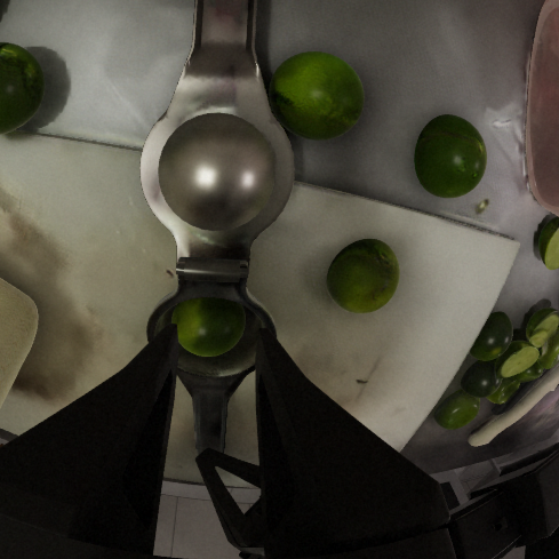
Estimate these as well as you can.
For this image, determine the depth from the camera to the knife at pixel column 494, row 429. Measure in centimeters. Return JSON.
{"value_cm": 32}
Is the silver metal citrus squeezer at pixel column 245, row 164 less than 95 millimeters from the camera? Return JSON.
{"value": false}
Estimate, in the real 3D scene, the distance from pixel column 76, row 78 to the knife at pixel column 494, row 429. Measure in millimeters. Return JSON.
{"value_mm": 480}
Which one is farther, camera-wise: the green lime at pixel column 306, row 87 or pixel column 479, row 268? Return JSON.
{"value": "pixel column 479, row 268"}
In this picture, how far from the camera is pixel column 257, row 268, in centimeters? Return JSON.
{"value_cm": 19}
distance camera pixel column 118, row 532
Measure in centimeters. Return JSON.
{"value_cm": 5}
